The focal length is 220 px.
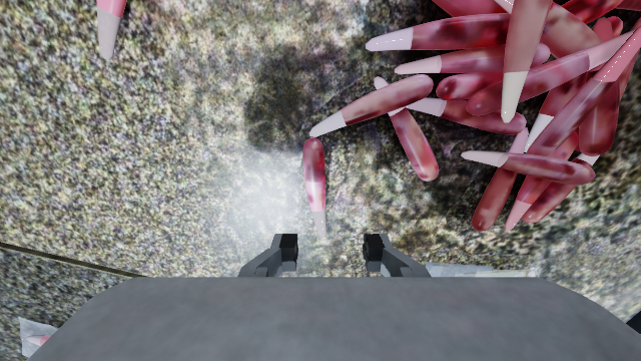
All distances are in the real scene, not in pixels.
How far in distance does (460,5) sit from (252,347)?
0.220 meters

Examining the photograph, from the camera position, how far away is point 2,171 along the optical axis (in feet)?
0.674

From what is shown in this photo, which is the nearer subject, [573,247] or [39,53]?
[39,53]

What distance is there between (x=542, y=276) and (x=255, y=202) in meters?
0.328

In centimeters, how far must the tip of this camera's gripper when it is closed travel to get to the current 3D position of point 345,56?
13.9

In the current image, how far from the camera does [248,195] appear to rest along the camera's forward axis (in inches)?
8.44

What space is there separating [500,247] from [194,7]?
352 millimetres

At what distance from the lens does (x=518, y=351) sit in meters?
0.070

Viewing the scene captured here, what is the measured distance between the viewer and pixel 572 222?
22.6 cm

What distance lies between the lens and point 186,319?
0.260ft

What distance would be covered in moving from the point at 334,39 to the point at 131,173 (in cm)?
21.5

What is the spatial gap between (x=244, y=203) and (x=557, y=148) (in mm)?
278

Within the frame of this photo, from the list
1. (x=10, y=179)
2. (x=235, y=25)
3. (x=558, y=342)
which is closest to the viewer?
(x=558, y=342)

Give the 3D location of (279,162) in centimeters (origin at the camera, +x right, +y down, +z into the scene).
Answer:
(-3.7, -1.6, 20.3)

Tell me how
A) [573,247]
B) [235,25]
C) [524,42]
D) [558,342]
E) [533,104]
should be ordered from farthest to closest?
[573,247], [533,104], [235,25], [524,42], [558,342]

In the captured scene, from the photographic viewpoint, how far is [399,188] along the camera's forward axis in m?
0.212

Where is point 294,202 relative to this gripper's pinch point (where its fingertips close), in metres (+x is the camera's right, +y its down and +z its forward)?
(-0.032, -0.020, 0.066)

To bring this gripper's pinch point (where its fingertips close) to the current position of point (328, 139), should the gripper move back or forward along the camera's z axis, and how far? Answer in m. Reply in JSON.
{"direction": "forward", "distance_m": 0.044}

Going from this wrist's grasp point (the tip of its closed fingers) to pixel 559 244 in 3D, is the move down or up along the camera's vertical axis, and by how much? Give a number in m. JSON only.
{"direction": "down", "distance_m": 0.026}

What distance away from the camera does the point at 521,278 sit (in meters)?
0.098

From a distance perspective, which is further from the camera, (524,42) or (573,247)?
(573,247)

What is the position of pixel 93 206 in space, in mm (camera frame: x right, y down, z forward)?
(-223, 25, 219)

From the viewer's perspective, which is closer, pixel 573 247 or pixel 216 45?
pixel 216 45

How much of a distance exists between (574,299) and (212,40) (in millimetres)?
248

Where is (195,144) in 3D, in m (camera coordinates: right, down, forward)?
(-0.110, -0.031, 0.197)

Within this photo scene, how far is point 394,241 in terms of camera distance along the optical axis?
0.234m

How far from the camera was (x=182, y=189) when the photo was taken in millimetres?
212
